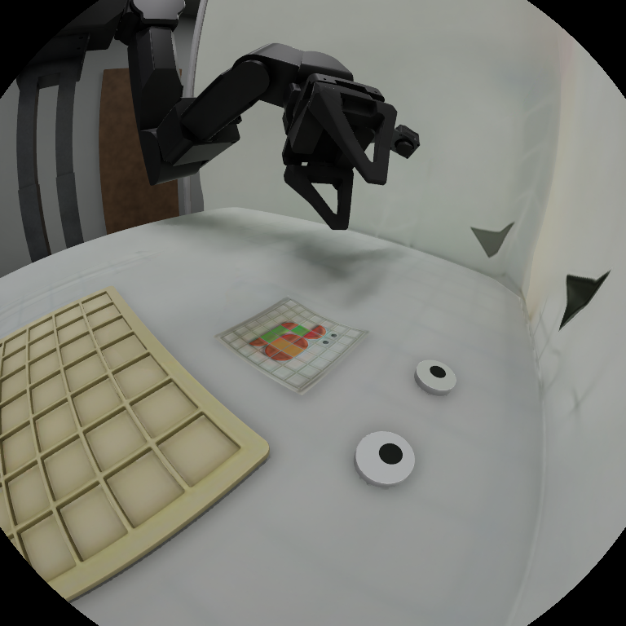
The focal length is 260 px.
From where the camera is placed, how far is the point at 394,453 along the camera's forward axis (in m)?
0.091

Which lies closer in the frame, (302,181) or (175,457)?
(175,457)

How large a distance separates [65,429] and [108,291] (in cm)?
14.5

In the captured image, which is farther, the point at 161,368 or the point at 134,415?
the point at 161,368

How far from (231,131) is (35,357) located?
0.383 meters

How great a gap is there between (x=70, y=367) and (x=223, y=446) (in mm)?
114

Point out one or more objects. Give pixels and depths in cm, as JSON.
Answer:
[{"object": "patterned card", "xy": [297, 366], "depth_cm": 13.7}]

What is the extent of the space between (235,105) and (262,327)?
0.843 feet

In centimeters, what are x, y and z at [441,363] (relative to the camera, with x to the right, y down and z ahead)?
(7.6, 3.0, 14.0)

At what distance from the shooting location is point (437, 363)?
14.0cm

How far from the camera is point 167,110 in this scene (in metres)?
0.325

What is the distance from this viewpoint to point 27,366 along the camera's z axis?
9.4 centimetres

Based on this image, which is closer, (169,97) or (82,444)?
(82,444)

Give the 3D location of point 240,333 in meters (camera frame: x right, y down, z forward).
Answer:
(-0.044, 0.013, 0.156)

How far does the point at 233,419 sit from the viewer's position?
0.100 meters

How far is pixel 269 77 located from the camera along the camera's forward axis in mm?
183

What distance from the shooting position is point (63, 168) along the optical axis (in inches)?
11.93

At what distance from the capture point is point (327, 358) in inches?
5.70
